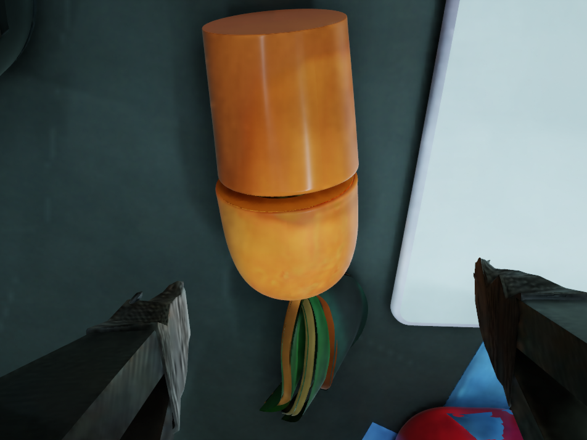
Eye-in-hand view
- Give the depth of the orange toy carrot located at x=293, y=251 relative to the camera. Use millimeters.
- 178 mm.
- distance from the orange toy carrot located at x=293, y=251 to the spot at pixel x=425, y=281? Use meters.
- 0.065 m.
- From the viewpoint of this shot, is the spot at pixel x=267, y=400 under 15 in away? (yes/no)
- Yes.
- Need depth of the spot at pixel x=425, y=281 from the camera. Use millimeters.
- 225 mm.
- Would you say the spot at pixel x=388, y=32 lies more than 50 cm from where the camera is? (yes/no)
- No.
